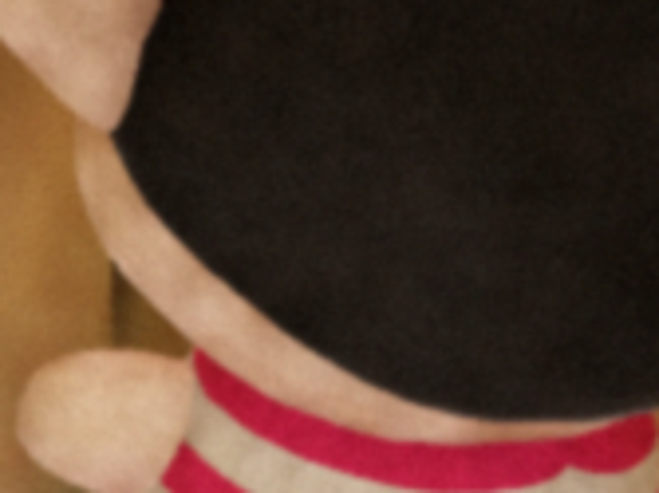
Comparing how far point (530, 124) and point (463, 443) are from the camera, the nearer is point (530, 124).
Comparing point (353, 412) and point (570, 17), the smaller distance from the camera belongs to point (570, 17).
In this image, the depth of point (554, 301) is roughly 0.104 meters.
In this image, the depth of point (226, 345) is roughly 0.123 meters.
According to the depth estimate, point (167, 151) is 0.110 meters from the camera.
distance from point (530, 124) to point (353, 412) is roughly 0.043 meters
